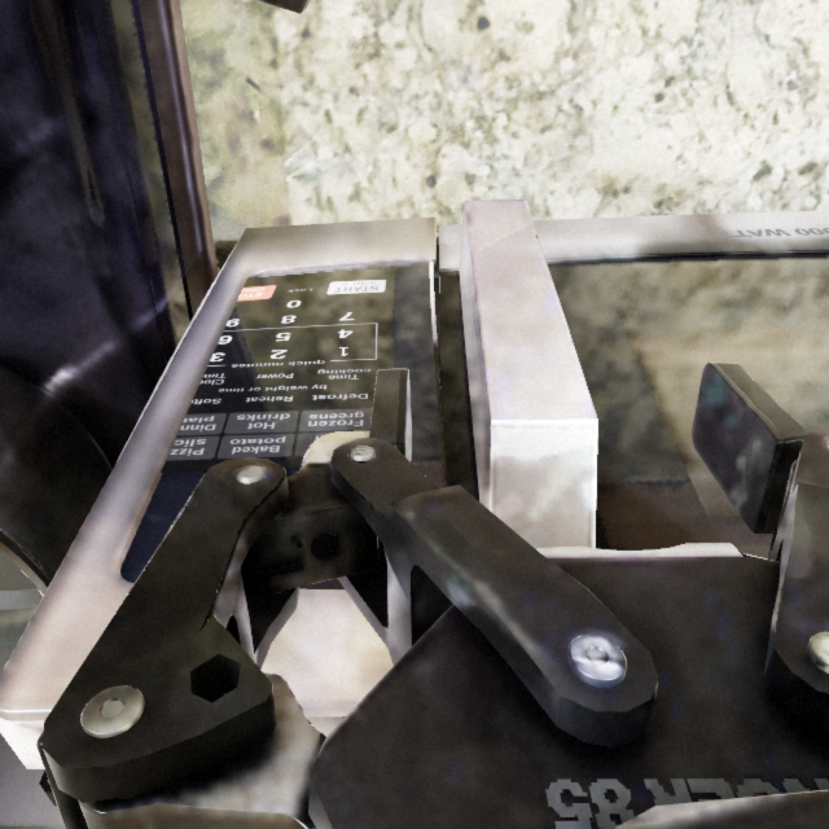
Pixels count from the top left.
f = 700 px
The sideways and vertical offset from the gripper's axis to pixel [683, 439] is 4 cm right and 2 cm down.
Pixel [373, 369] lies ahead of the gripper tips, along the gripper axis, by 6 cm.
Relative to the gripper, pixel [373, 369] is on the left.
Right now, pixel [640, 271] is 15 cm from the gripper tips.
Along the gripper's pointing direction, pixel [683, 439] lies ahead of the fingertips by 2 cm.
